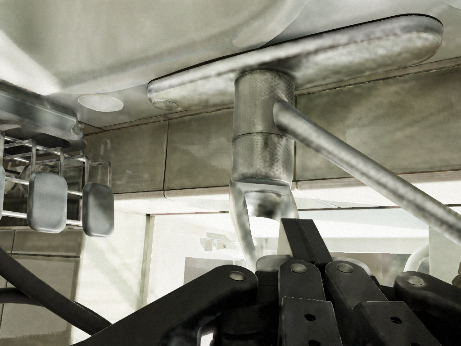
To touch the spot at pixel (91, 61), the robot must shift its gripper 6 inches left, 2 inches up and 11 inches forward.
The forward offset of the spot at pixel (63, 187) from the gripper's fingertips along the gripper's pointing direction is 10 inches.
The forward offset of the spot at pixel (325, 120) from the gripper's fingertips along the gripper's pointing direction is 9 inches.
